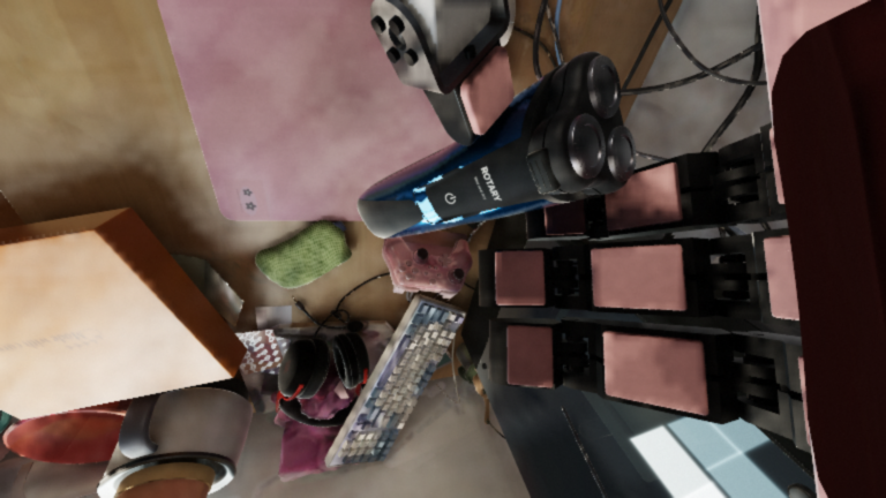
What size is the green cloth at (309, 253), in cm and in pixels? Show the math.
Actual size ≈ 13.7 cm
Edges: (266, 276), (344, 235)
Apparent size = √((344 - 266)² + (276 - 235)²) = 88 px
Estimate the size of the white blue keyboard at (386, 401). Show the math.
Actual size ≈ 38.3 cm
Edges: (352, 464), (442, 302)
Apparent size = √((442 - 352)² + (464 - 302)²) = 185 px
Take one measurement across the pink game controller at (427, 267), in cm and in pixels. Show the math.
Actual size ≈ 13.5 cm
Edges: (387, 267), (470, 268)
Apparent size = √((470 - 387)² + (268 - 267)²) = 83 px
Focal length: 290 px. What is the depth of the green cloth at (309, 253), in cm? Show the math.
Depth = focal length × actual size / apparent size = 290 × 13.7 / 88 = 45.1 cm
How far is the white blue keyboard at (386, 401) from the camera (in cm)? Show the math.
Depth = focal length × actual size / apparent size = 290 × 38.3 / 185 = 60.0 cm
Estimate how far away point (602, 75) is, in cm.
10.2
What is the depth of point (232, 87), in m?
0.312
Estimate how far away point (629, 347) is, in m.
0.106
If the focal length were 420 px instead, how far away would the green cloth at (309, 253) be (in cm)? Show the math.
Depth = focal length × actual size / apparent size = 420 × 13.7 / 88 = 65.4 cm
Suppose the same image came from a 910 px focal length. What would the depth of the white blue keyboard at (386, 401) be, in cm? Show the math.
Depth = focal length × actual size / apparent size = 910 × 38.3 / 185 = 188.4 cm
